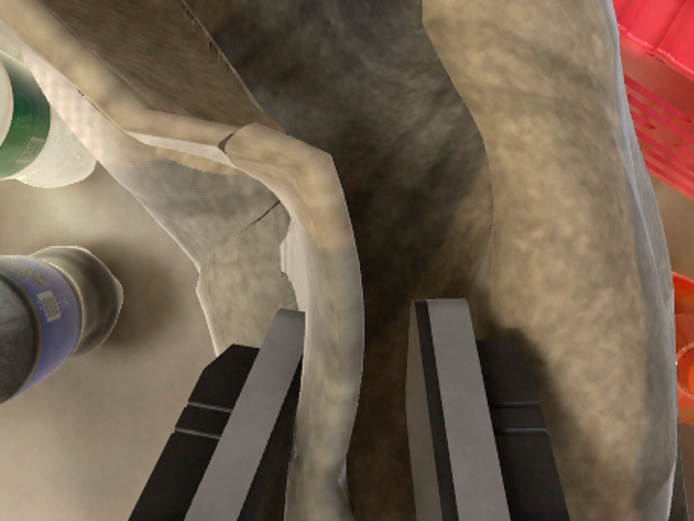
camera depth of point (x=111, y=151): 13.8 centimetres
farther from camera (point (x=462, y=138) vs point (x=653, y=494)): Point (x=462, y=138)
depth excess of point (x=691, y=290) over point (x=529, y=211): 45.2 centimetres
